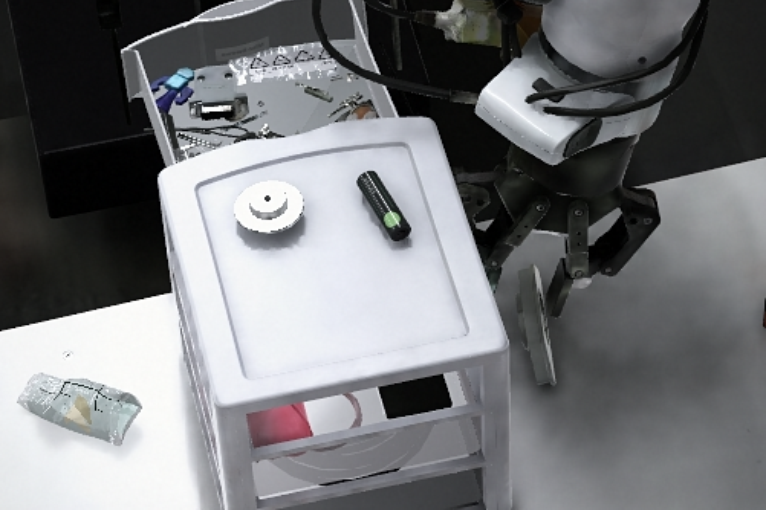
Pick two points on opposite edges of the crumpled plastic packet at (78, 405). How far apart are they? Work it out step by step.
Real span ≈ 3.6 cm
Opposite edges: (70, 430), (88, 378)
Span in pixels = √((88 − 70)² + (430 − 378)²) = 55 px
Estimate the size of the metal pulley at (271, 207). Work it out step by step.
Real span ≈ 4.4 cm
Opposite edges: (233, 207), (303, 207)
Span in pixels = 303 − 233 = 70 px
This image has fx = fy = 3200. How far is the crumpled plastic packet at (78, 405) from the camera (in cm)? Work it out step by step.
Depth = focal length × real span ÷ span in pixels = 3200 × 3.6 ÷ 55 = 209.5 cm
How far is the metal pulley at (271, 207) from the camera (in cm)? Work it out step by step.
Depth = focal length × real span ÷ span in pixels = 3200 × 4.4 ÷ 70 = 201.1 cm
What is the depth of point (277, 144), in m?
2.020
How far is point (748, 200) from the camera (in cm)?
218.4
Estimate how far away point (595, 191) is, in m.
2.007
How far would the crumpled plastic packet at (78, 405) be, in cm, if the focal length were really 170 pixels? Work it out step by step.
Depth = focal length × real span ÷ span in pixels = 170 × 3.6 ÷ 55 = 11.1 cm
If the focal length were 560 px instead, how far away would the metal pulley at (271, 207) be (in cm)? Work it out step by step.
Depth = focal length × real span ÷ span in pixels = 560 × 4.4 ÷ 70 = 35.2 cm
